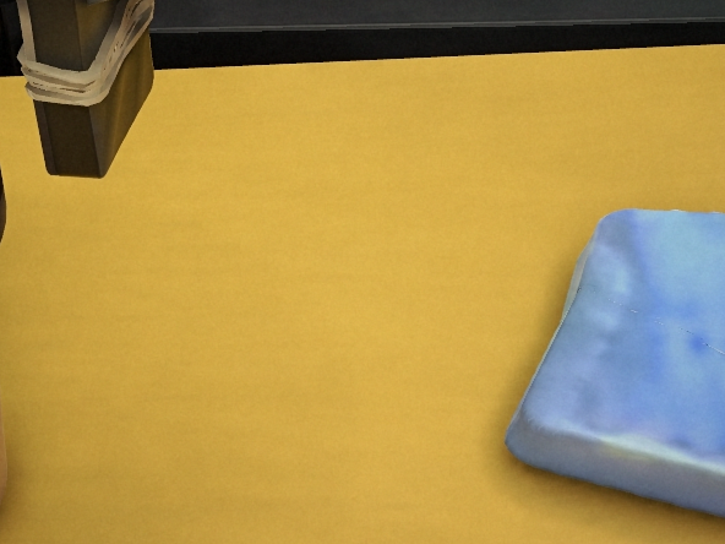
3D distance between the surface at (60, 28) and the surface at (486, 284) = 12.5 cm
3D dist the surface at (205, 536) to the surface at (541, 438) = 5.2 cm
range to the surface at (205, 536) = 25.1 cm
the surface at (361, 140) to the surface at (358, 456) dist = 8.3 cm
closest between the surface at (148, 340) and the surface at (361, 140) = the surface at (148, 340)
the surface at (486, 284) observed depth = 29.4 cm
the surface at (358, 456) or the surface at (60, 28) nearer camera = the surface at (60, 28)
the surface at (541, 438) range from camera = 25.2 cm
